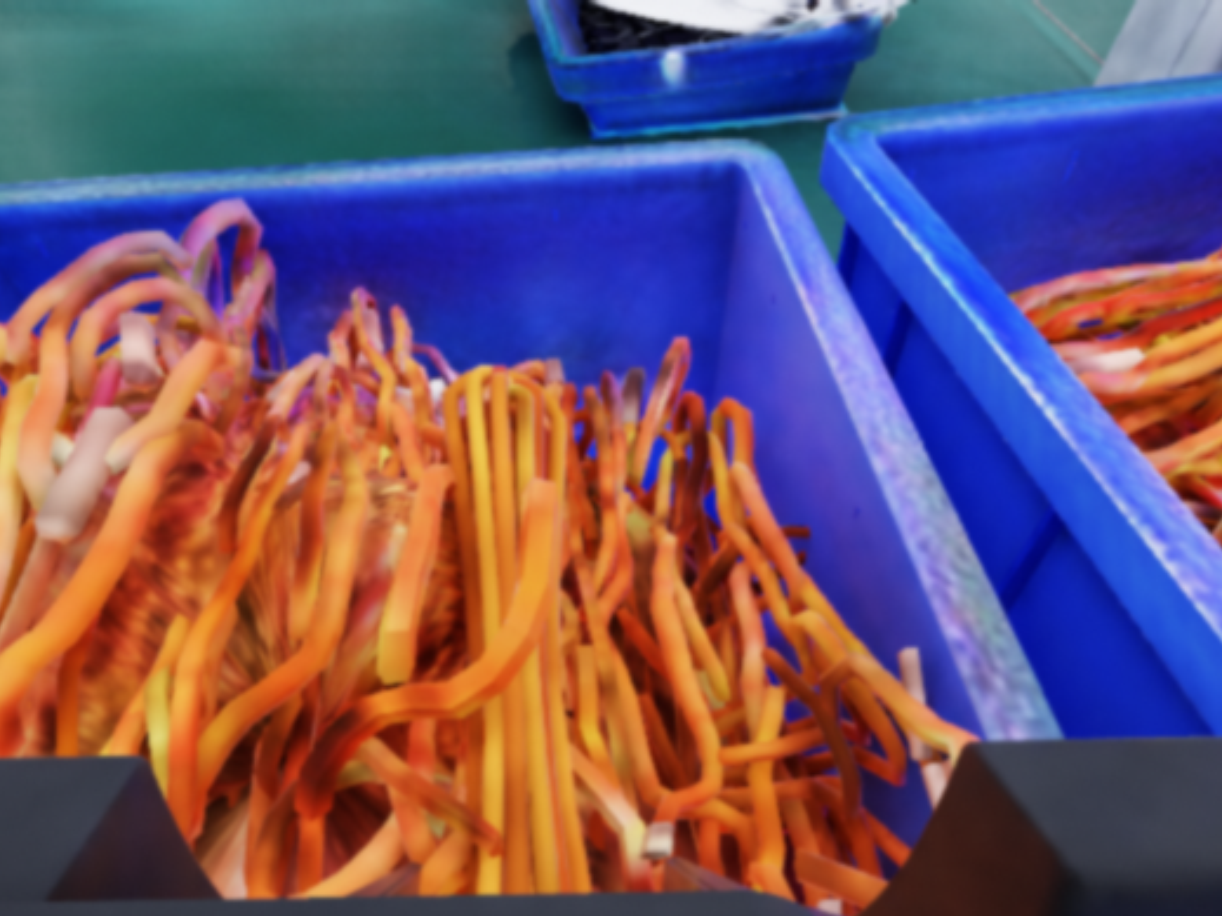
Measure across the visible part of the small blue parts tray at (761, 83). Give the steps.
Real size ≈ 22.7 cm
Edge pixels: (548, 69), (854, 69)
Size in pixels = 854 - 548 = 306 px
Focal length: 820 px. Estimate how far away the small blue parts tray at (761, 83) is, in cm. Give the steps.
Depth = focal length · real size / size in pixels = 820 · 22.7 / 306 = 60.8 cm
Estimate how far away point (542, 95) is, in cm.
66.1
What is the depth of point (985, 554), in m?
0.261
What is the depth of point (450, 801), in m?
0.146
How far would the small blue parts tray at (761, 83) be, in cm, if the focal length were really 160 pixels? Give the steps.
Depth = focal length · real size / size in pixels = 160 · 22.7 / 306 = 11.9 cm
